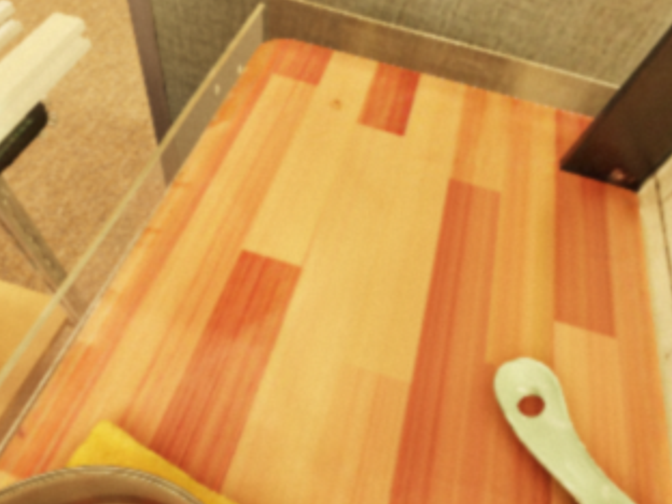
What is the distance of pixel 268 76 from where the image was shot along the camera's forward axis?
29.5 centimetres

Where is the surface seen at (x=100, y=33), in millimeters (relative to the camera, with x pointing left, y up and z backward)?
(577, 528, -1156)

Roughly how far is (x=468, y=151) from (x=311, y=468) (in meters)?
0.195

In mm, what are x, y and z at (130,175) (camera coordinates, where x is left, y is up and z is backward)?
(403, 145, -912)

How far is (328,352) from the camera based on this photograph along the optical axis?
0.639ft

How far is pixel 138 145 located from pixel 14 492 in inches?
37.09

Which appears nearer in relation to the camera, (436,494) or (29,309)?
(436,494)

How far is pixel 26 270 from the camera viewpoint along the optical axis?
76.8 centimetres

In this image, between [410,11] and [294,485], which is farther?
[410,11]

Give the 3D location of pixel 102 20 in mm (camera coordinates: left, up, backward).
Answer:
(587, 573, -1186)

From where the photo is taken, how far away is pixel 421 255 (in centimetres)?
23.0

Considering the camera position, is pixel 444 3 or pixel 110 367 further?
pixel 444 3

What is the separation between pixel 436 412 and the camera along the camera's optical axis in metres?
0.186

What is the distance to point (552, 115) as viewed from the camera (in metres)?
0.307

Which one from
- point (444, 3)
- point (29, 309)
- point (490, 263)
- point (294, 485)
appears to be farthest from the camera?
point (29, 309)

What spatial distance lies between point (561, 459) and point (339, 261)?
120 mm

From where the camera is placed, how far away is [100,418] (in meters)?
0.168

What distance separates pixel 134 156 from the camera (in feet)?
3.092

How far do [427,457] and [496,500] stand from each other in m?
0.028

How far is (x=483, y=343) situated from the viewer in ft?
0.678

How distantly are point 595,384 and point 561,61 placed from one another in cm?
22.4

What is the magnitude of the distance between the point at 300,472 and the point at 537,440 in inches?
3.61

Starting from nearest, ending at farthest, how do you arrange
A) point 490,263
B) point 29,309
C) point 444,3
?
point 490,263
point 444,3
point 29,309
